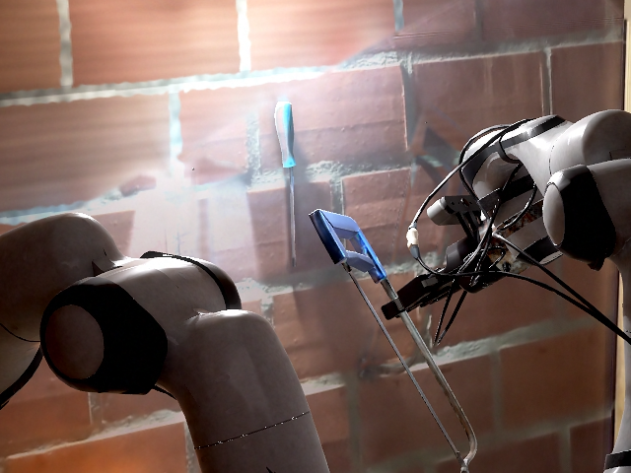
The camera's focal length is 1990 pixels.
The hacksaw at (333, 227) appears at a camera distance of 2.75 m.
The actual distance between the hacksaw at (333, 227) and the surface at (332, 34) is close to 0.35 m.
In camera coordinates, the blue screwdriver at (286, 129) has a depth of 2.85 m.
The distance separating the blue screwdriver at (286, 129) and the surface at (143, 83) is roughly 0.24 m.
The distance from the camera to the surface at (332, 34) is 2.94 m.
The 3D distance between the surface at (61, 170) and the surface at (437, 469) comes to 0.85 m.
